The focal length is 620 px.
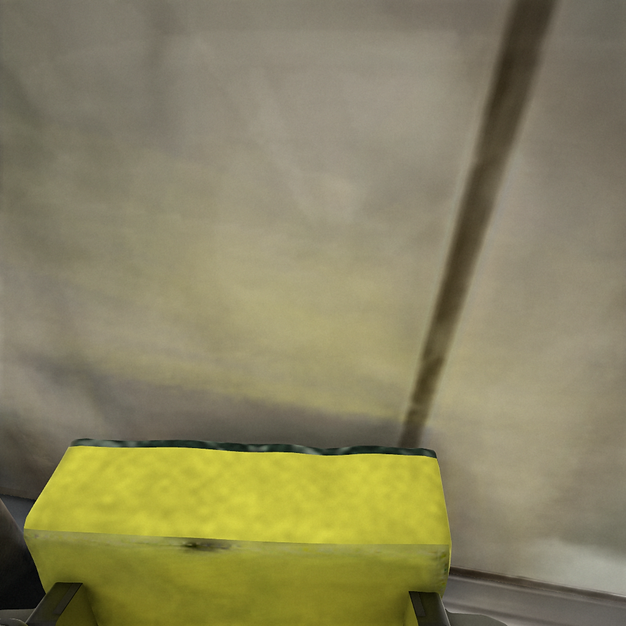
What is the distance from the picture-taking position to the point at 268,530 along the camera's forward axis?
11.8 centimetres

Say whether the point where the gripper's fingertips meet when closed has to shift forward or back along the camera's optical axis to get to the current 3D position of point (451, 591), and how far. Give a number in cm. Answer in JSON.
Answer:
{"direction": "forward", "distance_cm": 5.3}

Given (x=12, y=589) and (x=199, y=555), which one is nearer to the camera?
(x=199, y=555)

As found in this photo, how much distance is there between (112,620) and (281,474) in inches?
1.96

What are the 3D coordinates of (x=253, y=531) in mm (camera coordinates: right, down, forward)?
(-11, 42, 118)

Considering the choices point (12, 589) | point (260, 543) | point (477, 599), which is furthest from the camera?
point (477, 599)

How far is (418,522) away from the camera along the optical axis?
120 mm

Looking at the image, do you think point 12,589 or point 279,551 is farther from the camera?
point 12,589

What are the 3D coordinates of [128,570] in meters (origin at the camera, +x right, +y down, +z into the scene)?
(-0.036, 0.051, 0.122)

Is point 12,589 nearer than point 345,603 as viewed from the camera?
No

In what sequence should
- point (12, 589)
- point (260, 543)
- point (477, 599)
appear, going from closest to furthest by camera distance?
point (260, 543)
point (12, 589)
point (477, 599)

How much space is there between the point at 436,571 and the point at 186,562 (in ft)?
0.159

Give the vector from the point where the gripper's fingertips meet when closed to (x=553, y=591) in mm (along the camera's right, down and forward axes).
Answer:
(90, 25, 39)

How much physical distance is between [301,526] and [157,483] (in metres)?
0.031

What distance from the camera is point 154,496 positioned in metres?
0.123

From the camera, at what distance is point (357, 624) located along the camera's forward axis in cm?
13.0

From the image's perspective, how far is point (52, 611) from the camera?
115 mm

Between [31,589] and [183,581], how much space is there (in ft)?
0.291

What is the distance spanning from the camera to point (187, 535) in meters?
0.117

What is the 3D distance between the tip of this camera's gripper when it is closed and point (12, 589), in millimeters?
73

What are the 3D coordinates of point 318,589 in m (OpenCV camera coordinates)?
(0.001, 0.055, 0.124)

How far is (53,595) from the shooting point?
120mm

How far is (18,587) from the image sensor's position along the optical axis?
0.575 feet

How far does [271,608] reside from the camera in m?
0.128

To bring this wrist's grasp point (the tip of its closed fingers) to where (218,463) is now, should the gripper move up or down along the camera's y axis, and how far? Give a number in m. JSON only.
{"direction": "up", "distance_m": 0.032}

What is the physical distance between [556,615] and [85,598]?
160 millimetres

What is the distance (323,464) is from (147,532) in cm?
3.8
